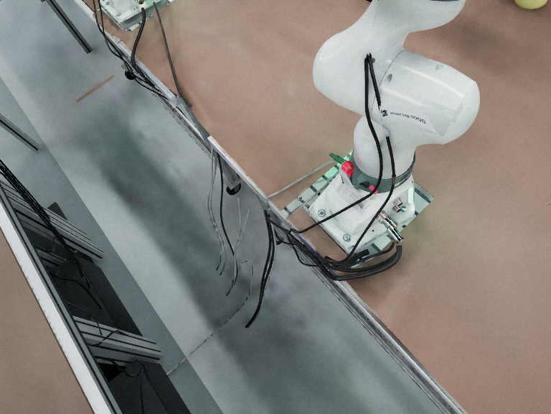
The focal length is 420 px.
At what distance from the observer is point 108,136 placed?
2.171 m

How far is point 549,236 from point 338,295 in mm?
716

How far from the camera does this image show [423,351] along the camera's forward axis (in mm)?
824

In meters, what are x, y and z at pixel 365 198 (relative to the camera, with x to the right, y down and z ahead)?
(0.170, -0.016, 0.808)

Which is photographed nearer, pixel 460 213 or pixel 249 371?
pixel 460 213

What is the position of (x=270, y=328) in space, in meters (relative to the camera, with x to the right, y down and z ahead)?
(-0.018, 0.468, 1.625)

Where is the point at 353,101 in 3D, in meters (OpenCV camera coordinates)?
(0.117, -0.158, 0.641)

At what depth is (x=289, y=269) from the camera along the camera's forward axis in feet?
5.609

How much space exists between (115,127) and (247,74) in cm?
125.7

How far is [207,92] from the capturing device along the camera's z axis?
3.908 ft

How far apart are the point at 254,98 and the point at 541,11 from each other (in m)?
0.761

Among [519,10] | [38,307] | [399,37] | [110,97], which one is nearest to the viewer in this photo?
[399,37]

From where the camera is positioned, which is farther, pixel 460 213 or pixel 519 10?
pixel 519 10

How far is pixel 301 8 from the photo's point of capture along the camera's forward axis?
1.258 meters

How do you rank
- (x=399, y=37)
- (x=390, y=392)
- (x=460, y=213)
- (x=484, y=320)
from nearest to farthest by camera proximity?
(x=399, y=37) → (x=484, y=320) → (x=460, y=213) → (x=390, y=392)

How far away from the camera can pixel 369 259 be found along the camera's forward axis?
3.009ft

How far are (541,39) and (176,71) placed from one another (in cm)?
96.7

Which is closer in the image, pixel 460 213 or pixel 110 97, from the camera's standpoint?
pixel 460 213

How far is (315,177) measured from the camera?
40.14 inches

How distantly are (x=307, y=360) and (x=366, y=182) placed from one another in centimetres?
96.1

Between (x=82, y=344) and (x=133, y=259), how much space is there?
0.865 metres

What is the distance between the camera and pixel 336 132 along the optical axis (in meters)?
1.060

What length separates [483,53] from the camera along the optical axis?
3.539 feet
